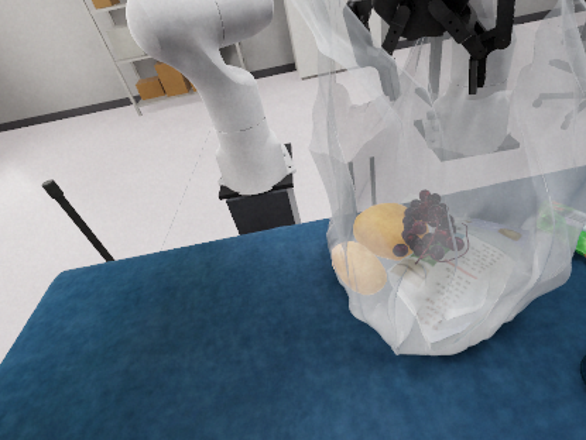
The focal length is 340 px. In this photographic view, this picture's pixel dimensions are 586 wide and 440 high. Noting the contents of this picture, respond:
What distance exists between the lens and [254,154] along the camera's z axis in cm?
71.7

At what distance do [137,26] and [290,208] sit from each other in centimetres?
42.4

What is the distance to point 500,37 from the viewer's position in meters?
0.272

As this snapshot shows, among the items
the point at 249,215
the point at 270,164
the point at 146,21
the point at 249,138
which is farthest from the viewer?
the point at 249,215

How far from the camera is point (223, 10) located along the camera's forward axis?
0.574 meters

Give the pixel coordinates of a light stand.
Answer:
[79, 223]

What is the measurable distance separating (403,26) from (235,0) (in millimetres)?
394

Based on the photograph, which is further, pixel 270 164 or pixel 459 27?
pixel 270 164

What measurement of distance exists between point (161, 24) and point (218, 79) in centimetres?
11.4

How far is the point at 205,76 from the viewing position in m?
0.614

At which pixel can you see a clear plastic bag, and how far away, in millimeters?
(510,210), 293 millimeters

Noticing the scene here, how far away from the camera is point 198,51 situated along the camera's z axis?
1.900 feet

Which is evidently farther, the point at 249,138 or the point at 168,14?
the point at 249,138

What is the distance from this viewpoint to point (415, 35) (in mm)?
301

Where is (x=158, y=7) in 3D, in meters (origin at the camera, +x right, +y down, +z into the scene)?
(-0.196, -0.313, 0.533)

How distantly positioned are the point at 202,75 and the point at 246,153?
0.163 metres

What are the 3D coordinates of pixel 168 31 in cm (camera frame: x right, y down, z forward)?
(-18.7, -28.6, 54.7)

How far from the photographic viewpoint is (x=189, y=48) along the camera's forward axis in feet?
1.880

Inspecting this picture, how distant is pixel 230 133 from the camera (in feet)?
2.257
